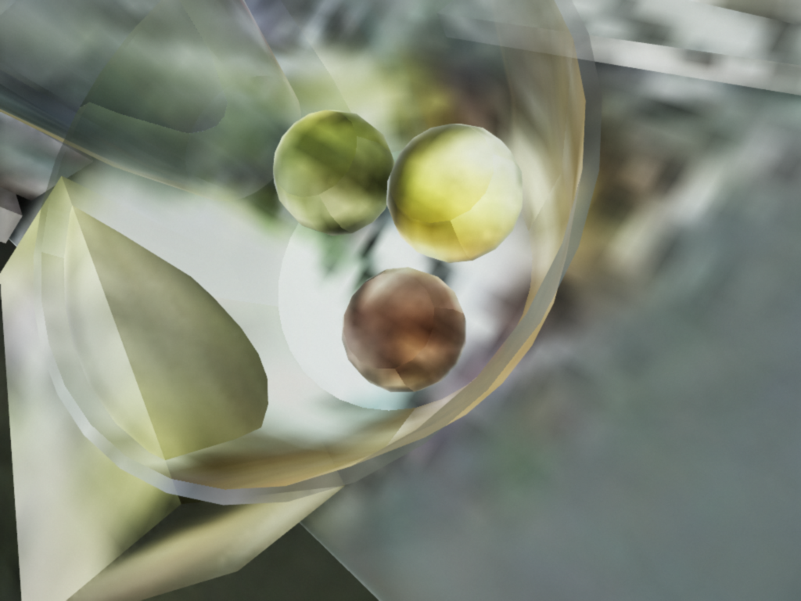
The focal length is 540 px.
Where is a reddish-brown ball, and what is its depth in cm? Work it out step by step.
Position in the image: (418, 342)
Edges: (360, 374), (448, 286)
Apparent span = sqrt((448 - 360)^2 + (374 - 286)^2) = 124 px
Physical span: about 3.3 cm
Distance = focal length * physical span / apparent span = 540 * 3.3 / 124 = 14.4 cm
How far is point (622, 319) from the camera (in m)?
0.152
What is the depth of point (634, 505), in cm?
13.9
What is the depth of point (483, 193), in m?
0.138
